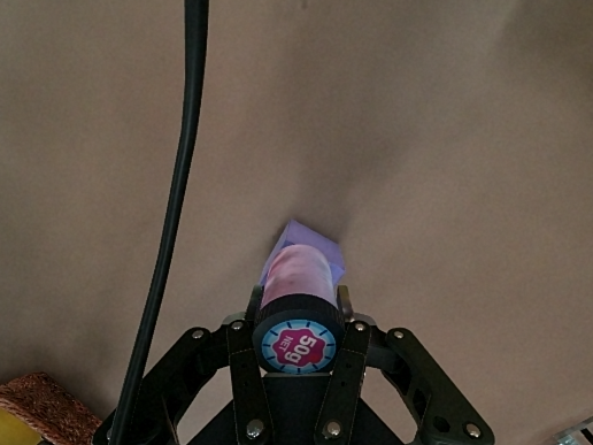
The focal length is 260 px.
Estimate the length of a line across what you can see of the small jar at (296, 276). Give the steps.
Actual size ≈ 4.3 cm
Endpoints: (267, 277), (331, 276)
Size in pixels = sqrt((331 - 267)^2 + (277 - 276)^2) = 64 px
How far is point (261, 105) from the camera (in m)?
0.228
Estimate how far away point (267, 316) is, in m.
0.129
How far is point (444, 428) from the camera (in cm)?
9.3
